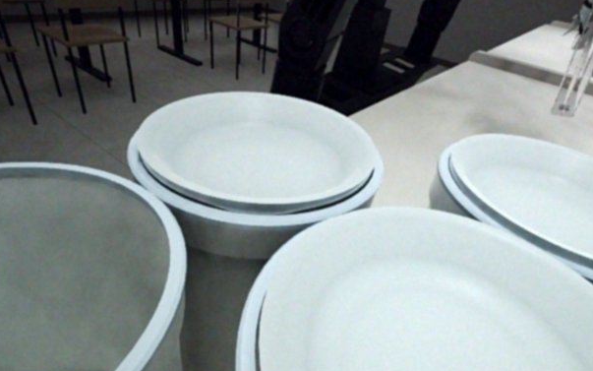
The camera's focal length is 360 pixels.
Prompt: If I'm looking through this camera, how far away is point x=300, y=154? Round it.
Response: 0.18 meters

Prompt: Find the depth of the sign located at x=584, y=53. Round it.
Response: 0.35 meters

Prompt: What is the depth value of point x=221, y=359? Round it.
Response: 0.16 meters

